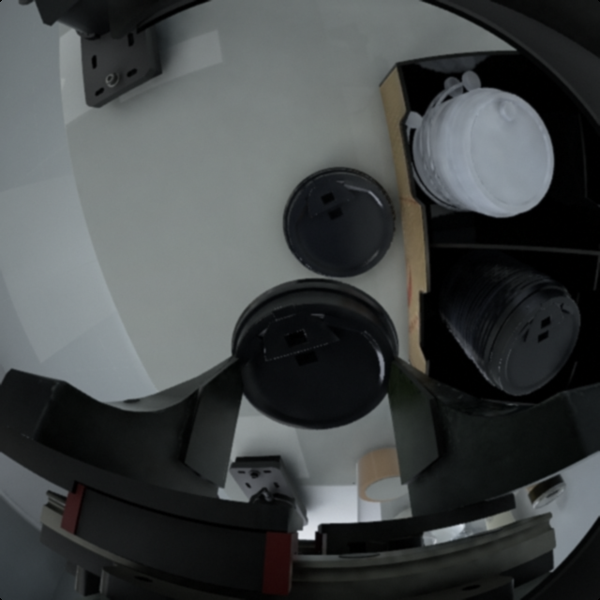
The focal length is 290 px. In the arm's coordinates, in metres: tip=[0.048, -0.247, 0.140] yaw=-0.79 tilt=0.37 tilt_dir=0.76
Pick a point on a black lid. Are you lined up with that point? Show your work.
Black lid: pixel (327, 230)
Spot straight below the gripper: (314, 278)
Gap right in the image ≈ 0.011 m
Gap up in the image ≈ 0.044 m
Image right, in the arm's axes = (cos(yaw), sin(yaw)) = (cos(-0.79), sin(-0.79)) = (0.704, -0.710)
Image up, in the arm's axes = (-sin(yaw), cos(yaw)) = (0.710, 0.704)
Move = gap right × image right + gap up × image up = 0.011 × (0.704, -0.710) + 0.044 × (0.710, 0.704) = (0.039, 0.023) m
New position = tip + move = (0.048, -0.247) + (0.039, 0.023) = (0.087, -0.224) m
Length of the move = √(0.039² + 0.023²) = 0.045 m
Lined up (within 0.02 m)? 0.045 ≥ 0.02, so no
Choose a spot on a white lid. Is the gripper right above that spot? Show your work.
White lid: pixel (413, 120)
Spot straight below the gripper: (314, 278)
Gap right in the image ≈ 0.076 m
Gap up in the image ≈ 0.132 m
Image right, in the arm's axes = (cos(yaw), sin(yaw)) = (cos(-0.79), sin(-0.79)) = (0.704, -0.710)
Image up, in the arm's axes = (-sin(yaw), cos(yaw)) = (0.710, 0.704)
Move = gap right × image right + gap up × image up = 0.076 × (0.704, -0.710) + 0.132 × (0.710, 0.704) = (0.147, 0.039) m
New position = tip + move = (0.048, -0.247) + (0.147, 0.039) = (0.195, -0.208) m
Length of the move = √(0.147² + 0.039²) = 0.152 m
Lined up (within 0.02 m)? 0.152 ≥ 0.02, so no
